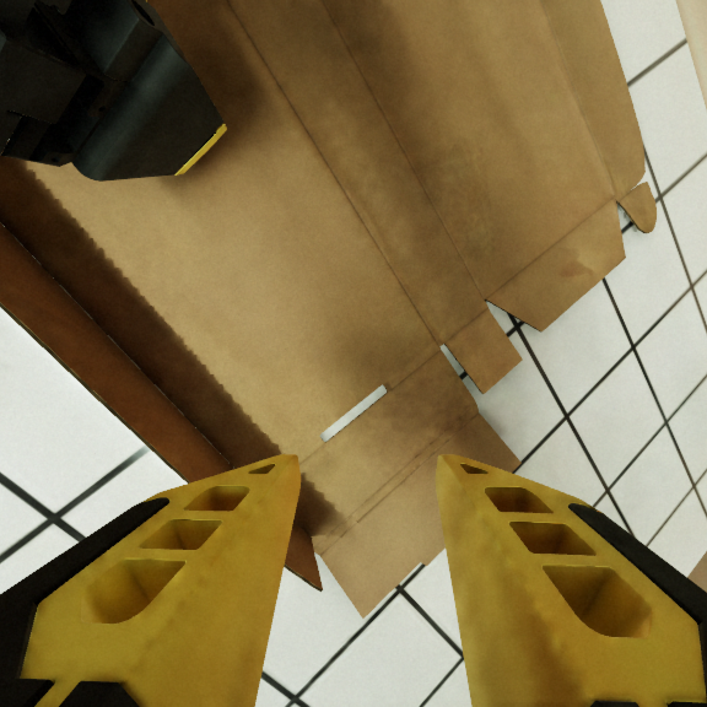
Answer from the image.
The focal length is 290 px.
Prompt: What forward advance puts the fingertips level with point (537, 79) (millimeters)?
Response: In the pointing direction, the distance still to close between the jaws and point (537, 79) is 214 mm.

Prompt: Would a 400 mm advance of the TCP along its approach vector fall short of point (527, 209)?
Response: no

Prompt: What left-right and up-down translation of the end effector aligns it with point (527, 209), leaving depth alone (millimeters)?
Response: To aim the arm at point (527, 209), jog it 120 mm to the right and 81 mm up.

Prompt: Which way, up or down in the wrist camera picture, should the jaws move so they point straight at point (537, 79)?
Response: In the gripper's camera frame, the direction toward point (537, 79) is up.

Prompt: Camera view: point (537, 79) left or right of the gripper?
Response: Aligning the TCP with point (537, 79) requires a shift to the right.

